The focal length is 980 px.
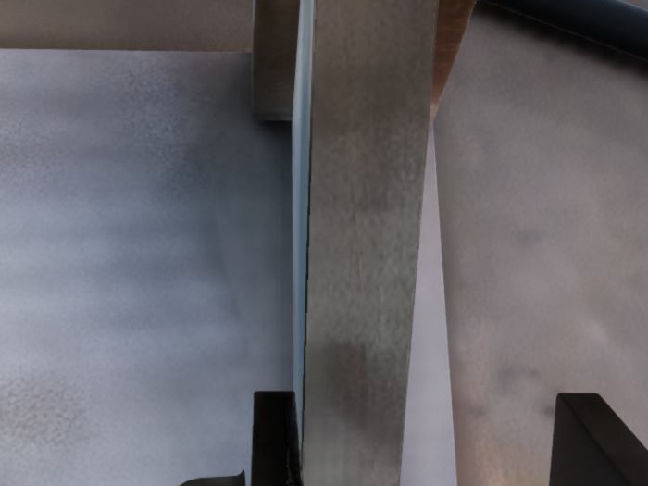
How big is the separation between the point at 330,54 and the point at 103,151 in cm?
12.8

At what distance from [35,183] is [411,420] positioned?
126 millimetres

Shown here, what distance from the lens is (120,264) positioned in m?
0.271

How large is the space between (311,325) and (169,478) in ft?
0.263

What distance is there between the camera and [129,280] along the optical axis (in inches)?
10.62

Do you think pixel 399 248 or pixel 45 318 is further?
pixel 45 318

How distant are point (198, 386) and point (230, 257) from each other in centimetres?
3.8

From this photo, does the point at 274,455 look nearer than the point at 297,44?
Yes

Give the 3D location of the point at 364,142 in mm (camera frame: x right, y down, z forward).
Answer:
(7, -19, 180)

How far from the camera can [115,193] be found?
0.914ft

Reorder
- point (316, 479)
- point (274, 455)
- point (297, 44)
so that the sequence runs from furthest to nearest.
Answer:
point (297, 44)
point (316, 479)
point (274, 455)

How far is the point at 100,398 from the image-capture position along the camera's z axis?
25.8cm

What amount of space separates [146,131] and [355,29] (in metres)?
0.128

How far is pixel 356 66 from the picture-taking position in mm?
174

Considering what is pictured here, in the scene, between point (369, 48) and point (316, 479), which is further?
point (316, 479)

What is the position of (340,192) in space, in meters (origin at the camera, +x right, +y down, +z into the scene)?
(0.003, -0.010, 0.184)

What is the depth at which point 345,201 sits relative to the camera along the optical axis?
18.5 centimetres

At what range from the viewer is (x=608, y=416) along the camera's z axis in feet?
0.512

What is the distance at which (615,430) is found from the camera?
5.94 inches

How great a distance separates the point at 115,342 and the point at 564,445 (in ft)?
0.458

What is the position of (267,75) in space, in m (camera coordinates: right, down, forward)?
(-0.016, -0.046, 0.265)

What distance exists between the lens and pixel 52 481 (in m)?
0.249

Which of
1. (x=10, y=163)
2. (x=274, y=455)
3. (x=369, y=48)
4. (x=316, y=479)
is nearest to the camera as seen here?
(x=274, y=455)
